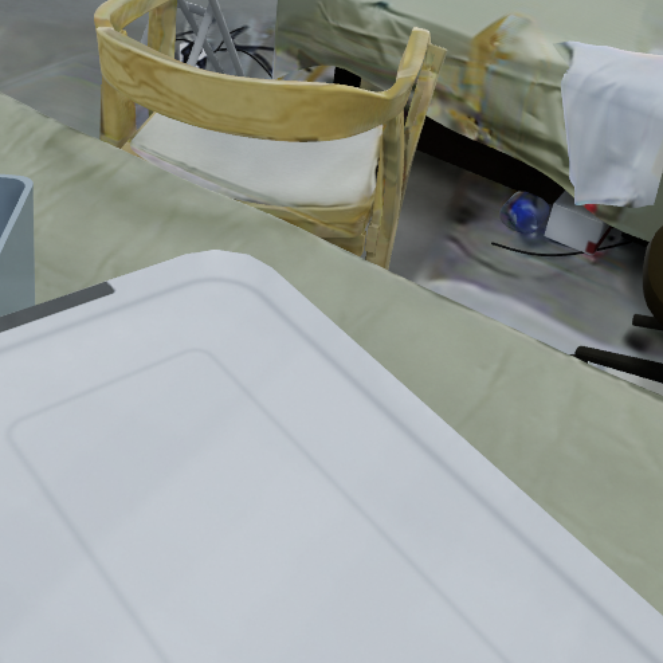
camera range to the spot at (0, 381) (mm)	624
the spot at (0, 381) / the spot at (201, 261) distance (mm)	191
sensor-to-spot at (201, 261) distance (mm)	747
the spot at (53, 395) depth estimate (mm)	619
